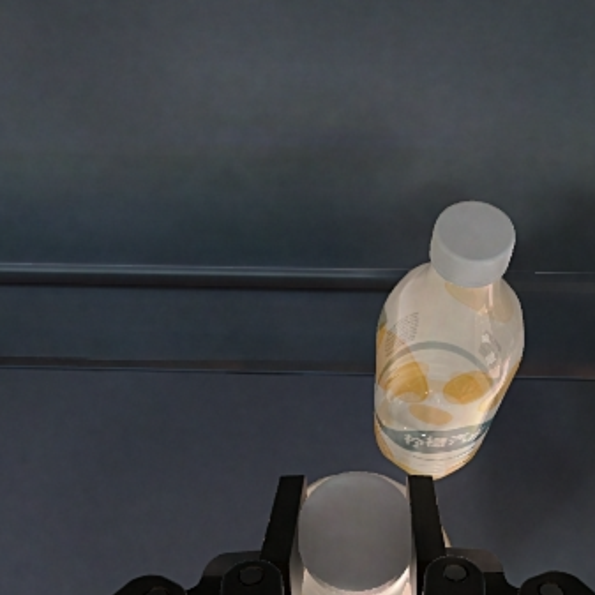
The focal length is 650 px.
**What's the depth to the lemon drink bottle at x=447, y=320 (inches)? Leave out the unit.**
10.0

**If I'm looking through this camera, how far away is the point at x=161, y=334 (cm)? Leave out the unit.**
43.1

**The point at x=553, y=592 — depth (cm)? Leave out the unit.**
11.4

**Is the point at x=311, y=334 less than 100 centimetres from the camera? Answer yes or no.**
yes

